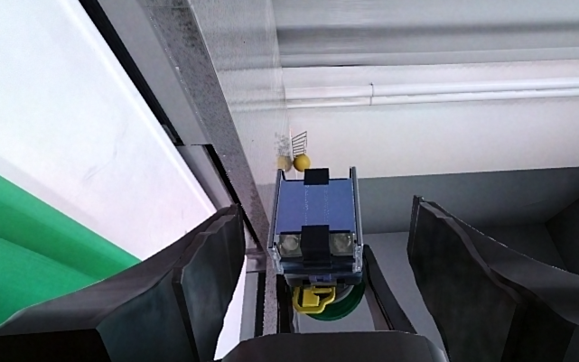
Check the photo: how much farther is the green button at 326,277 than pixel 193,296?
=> Looks like 29 mm.
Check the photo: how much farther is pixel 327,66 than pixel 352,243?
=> Looks like 952 mm.
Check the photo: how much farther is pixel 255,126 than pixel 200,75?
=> Looks like 208 mm.
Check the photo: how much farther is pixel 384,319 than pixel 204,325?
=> Looks like 56 mm.
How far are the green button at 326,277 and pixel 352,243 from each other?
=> Close to 20 mm.
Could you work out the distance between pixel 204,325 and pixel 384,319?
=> About 90 mm apart.
